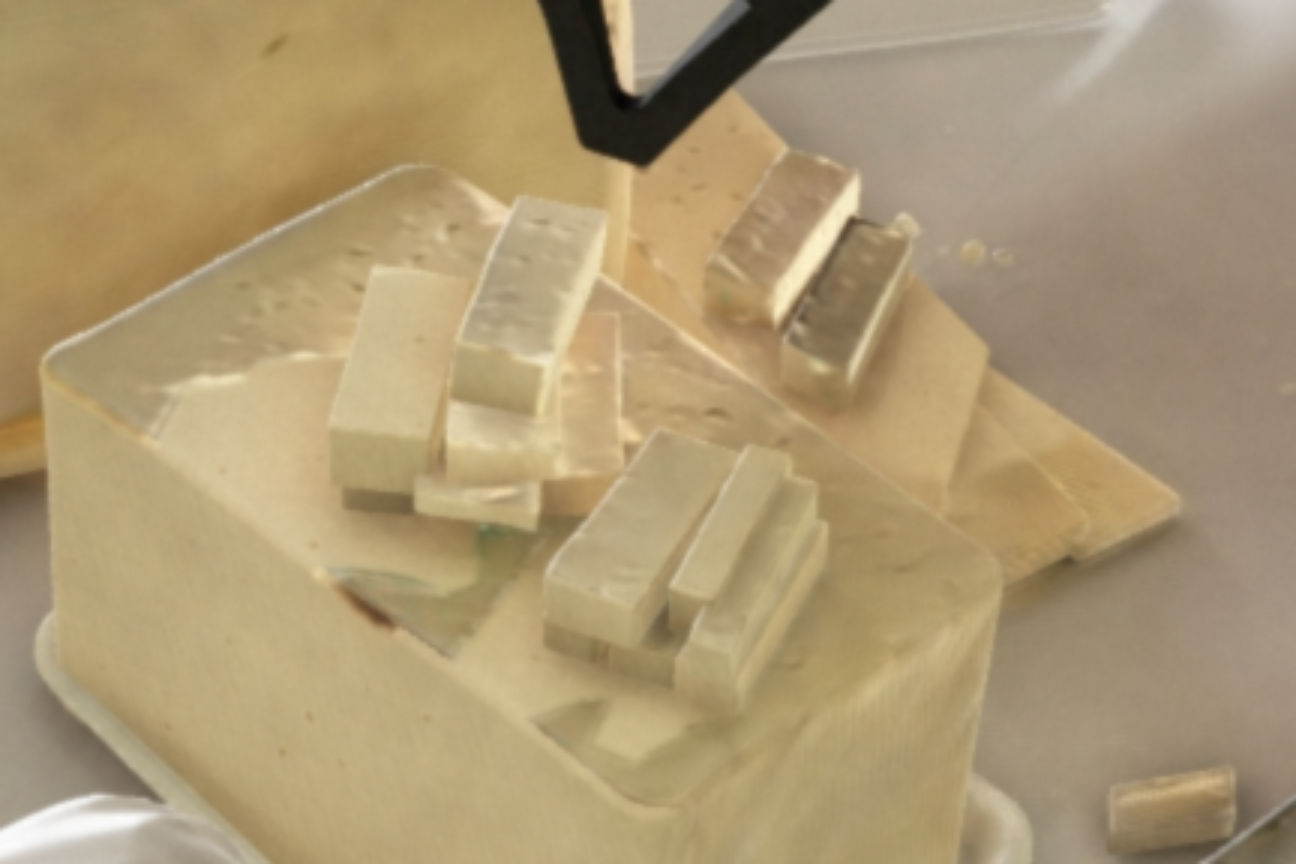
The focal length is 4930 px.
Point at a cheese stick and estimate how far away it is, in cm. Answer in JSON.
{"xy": [526, 316], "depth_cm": 93.9}
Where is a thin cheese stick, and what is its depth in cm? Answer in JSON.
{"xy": [727, 637], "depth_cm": 89.9}
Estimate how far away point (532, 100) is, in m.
1.060
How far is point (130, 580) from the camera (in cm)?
98.2
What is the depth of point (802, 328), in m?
1.089
